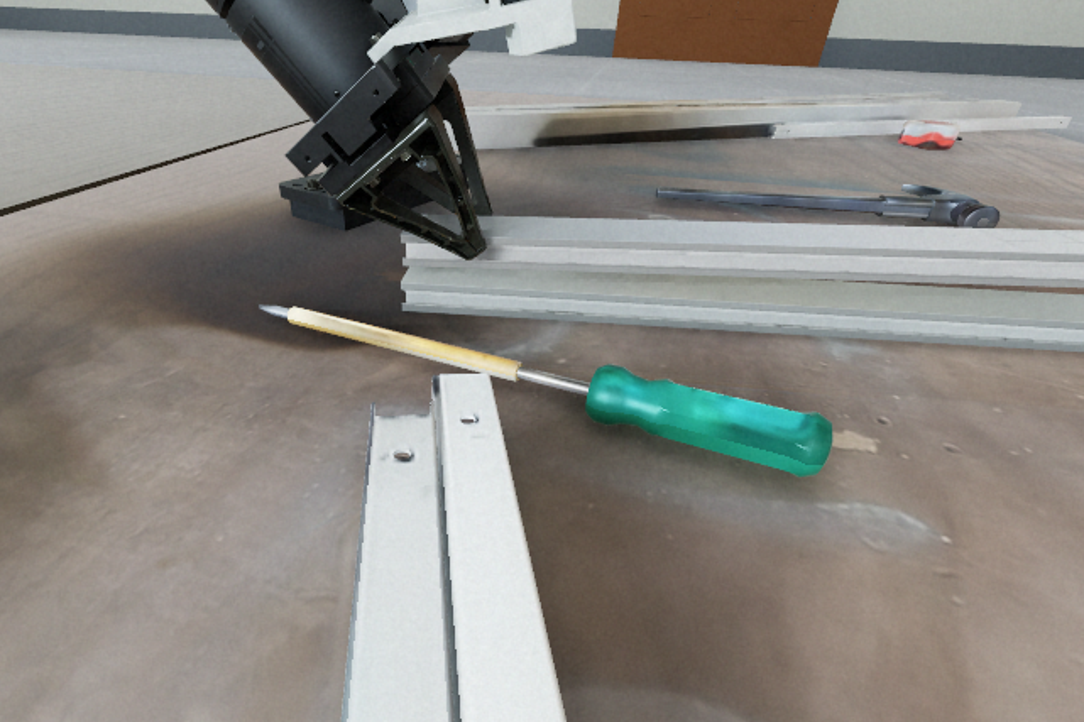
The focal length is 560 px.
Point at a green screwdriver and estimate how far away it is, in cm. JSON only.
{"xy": [733, 437], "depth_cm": 21.4}
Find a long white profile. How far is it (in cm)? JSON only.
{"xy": [408, 646], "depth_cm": 11.0}
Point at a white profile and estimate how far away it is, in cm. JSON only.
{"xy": [968, 266], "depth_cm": 30.2}
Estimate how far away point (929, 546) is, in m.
0.192
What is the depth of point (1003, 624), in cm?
16.8
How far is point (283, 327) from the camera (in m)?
0.312
